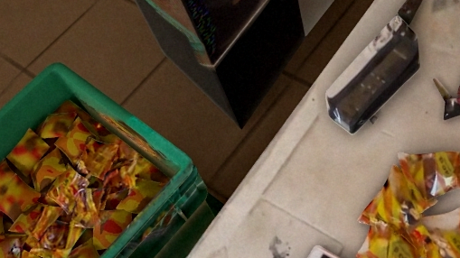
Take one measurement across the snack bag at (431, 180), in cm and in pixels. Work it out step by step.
Physical size ≈ 6.3 cm
Edges: (428, 153), (434, 197)
Size in the image = √((434 − 428)² + (197 − 153)²) = 44 px
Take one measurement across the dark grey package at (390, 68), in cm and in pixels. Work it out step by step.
Physical size ≈ 8.7 cm
Edges: (366, 47), (405, 82)
Size in the image = √((405 − 366)² + (82 − 47)²) = 52 px
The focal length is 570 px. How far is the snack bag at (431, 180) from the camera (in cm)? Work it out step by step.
Depth = focal length × physical size / size in the image = 570 × 6.3 / 44 = 81.6 cm
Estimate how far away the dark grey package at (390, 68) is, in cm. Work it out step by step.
Depth = focal length × physical size / size in the image = 570 × 8.7 / 52 = 95.4 cm
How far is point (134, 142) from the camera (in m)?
1.091
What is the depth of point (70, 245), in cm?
94.2
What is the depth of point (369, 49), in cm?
92.6
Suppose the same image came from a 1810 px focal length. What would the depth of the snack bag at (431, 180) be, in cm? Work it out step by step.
Depth = focal length × physical size / size in the image = 1810 × 6.3 / 44 = 259.2 cm
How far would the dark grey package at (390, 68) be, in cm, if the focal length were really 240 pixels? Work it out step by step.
Depth = focal length × physical size / size in the image = 240 × 8.7 / 52 = 40.2 cm
